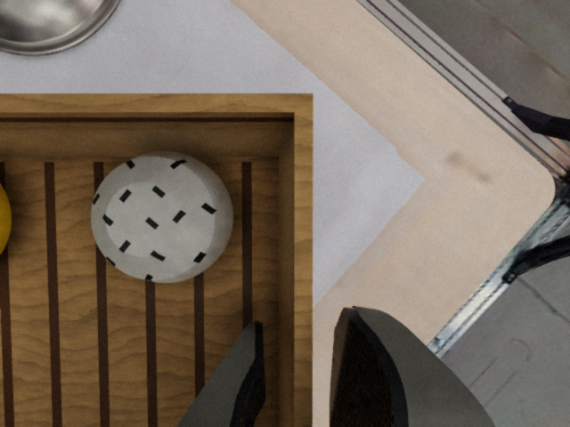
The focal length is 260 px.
the point at (83, 170) depth estimate = 0.104 m
closer one (the point at (202, 28), the white speckled ball at (166, 229)) = the white speckled ball at (166, 229)
the point at (75, 230) distance from lens = 0.105 m
the point at (290, 5) observed depth = 0.211 m
deeper object, the point at (77, 372) vs the point at (165, 193) = the point at (77, 372)
